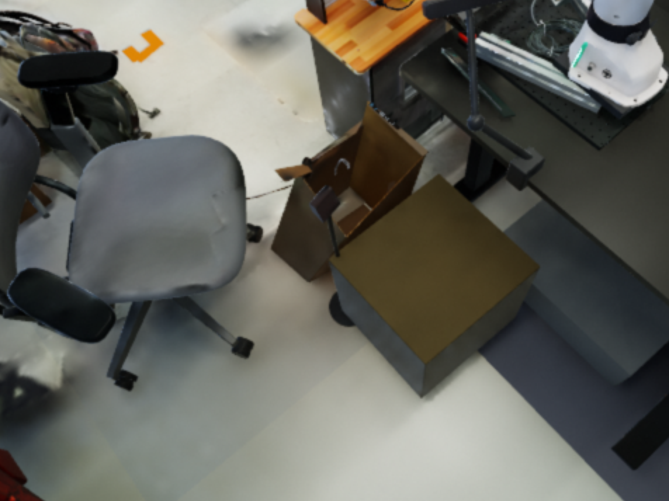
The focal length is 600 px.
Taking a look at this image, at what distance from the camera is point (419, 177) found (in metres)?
2.180

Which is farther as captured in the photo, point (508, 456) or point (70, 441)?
point (70, 441)

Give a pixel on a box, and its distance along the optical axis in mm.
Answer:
(443, 303), 1533 mm

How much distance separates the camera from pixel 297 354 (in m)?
1.931

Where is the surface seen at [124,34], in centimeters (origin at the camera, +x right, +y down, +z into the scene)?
(-89.0, -91.4, 265.0)

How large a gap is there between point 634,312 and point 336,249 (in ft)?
2.992

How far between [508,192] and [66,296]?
4.883 ft

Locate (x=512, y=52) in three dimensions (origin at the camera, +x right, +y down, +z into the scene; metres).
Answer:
(0.420, -0.464, 1.424)

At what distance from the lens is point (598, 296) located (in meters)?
1.752

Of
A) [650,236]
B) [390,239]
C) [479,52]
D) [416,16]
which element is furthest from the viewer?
[416,16]

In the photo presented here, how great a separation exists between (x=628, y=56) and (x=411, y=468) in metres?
1.223

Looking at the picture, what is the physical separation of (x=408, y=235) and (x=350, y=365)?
51.2cm

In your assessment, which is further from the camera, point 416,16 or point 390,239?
point 416,16

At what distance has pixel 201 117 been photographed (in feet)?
7.902

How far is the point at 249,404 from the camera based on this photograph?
187.4 cm

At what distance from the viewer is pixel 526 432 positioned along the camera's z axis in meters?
1.741

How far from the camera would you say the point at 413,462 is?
1.739 metres

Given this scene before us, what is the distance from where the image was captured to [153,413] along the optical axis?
6.220 feet
